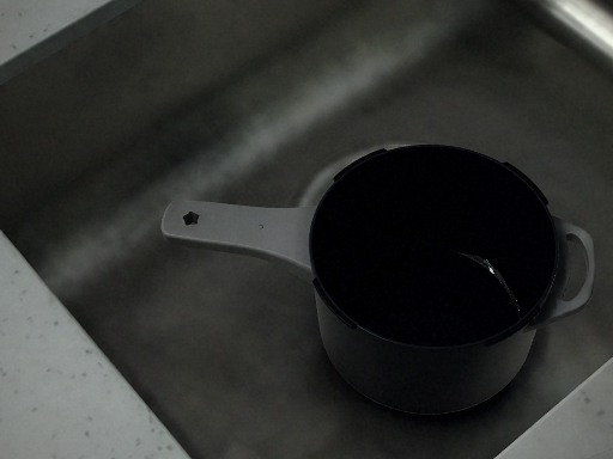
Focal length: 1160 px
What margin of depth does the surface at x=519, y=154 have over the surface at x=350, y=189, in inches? That's about 3.4 inches.
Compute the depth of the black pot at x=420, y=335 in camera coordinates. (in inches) The depth is 23.1 inches.
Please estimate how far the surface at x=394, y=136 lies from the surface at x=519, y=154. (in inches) Just about 2.8 inches.
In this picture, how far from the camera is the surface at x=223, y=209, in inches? Roughly 21.7 inches.
